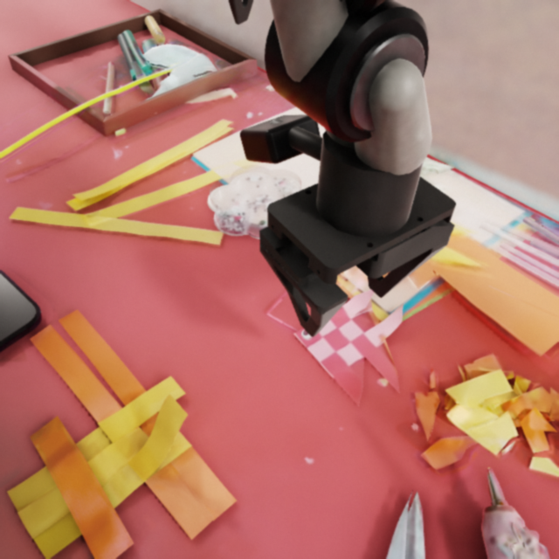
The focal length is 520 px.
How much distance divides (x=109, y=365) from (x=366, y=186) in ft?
0.815

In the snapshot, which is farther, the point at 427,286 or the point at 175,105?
the point at 175,105

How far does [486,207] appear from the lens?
1.760 feet

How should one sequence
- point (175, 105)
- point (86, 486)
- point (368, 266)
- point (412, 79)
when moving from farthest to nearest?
point (175, 105)
point (86, 486)
point (368, 266)
point (412, 79)

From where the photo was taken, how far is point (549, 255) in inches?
19.20

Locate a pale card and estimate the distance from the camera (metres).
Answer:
(479, 203), 0.540 metres

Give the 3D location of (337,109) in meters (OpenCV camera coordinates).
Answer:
(0.024, -0.070, 0.216)

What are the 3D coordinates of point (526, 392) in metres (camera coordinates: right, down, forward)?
(0.183, 0.084, 0.388)

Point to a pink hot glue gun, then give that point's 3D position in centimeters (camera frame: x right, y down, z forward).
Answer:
[506, 539], at (13.0, 14.9, 30.1)

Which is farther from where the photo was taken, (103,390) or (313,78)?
(103,390)

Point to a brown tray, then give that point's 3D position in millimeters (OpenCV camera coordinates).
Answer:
(55, 51), at (-315, -321, 735)

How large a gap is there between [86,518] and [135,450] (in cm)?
5.0

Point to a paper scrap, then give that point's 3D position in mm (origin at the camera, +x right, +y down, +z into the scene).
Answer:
[478, 390], at (145, 81, 382)

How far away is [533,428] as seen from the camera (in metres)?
0.371

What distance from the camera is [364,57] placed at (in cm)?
20.5

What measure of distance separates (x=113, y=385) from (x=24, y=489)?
88 millimetres

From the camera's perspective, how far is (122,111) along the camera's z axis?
24.36 inches

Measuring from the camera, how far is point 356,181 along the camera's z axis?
0.274 meters

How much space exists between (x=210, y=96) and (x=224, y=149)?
0.403 feet

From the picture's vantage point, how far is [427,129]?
24.7 cm

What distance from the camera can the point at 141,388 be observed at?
1.286 feet
